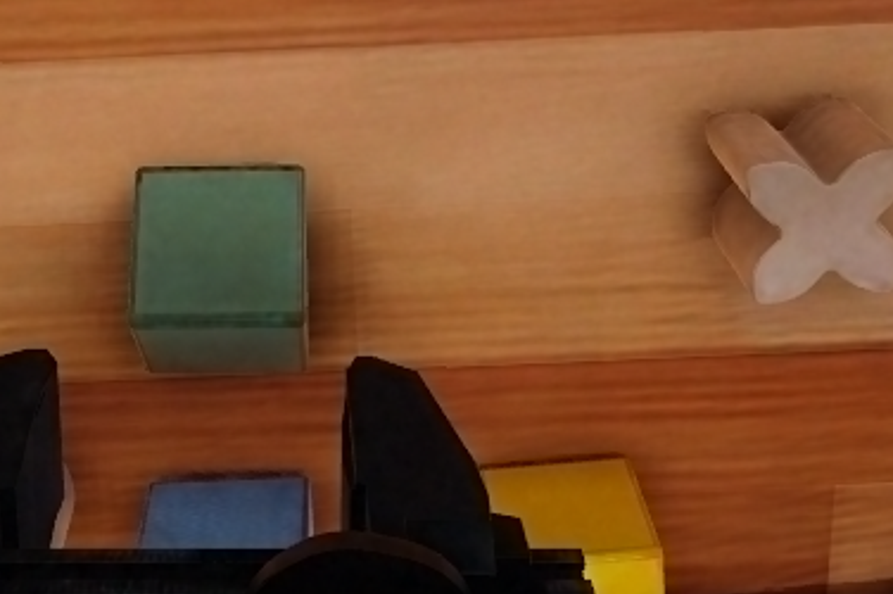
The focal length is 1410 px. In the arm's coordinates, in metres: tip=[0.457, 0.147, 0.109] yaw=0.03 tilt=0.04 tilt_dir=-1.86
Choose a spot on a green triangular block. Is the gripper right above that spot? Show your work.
Green triangular block: pixel (214, 279)
Spot straight below the gripper: (216, 338)
Offset right in the image ≈ 0.000 m
Offset up in the image ≈ 0.010 m
Image right, in the arm's axes = (cos(yaw), sin(yaw)) = (cos(0.03), sin(0.03)) = (1.000, 0.030)
Image up, in the arm's axes = (-sin(yaw), cos(yaw)) = (-0.030, 1.000)
Move = offset right · image right + offset up · image up = 0.000 · (1.000, 0.030) + 0.010 · (-0.030, 1.000) = (0.000, 0.010) m
New position = tip + move = (0.457, 0.147) + (0.000, 0.010) = (0.457, 0.157) m
Distance to move = √(0.000² + 0.010²) = 0.010 m
Lined up (within 0.02 m)? 0.010 < 0.02, so yes
